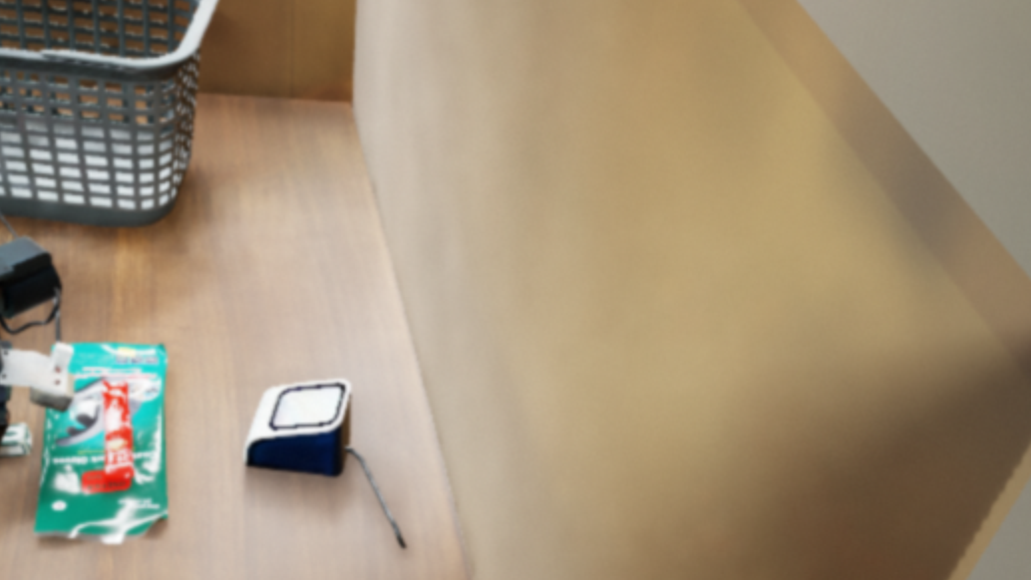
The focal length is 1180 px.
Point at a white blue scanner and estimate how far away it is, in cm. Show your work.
Pixel: (304, 417)
Opposite edges: (251, 427), (350, 427)
Size in the image = 350 - 251 = 99 px
True size ≈ 11.1 cm
Distance from the camera = focal length · true size / size in the image = 1180 · 11.1 / 99 = 132.3 cm
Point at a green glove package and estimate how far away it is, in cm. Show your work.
Pixel: (78, 439)
Opposite edges: (43, 443), (165, 443)
Size in the image = 165 - 43 = 122 px
True size ≈ 13.5 cm
Distance from the camera = focal length · true size / size in the image = 1180 · 13.5 / 122 = 130.6 cm
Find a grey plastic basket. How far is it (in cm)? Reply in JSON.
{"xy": [32, 176], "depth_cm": 157.8}
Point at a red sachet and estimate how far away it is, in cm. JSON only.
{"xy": [116, 445], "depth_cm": 132.4}
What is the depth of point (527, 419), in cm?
104.2
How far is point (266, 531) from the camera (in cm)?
129.0
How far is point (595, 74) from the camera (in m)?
0.824
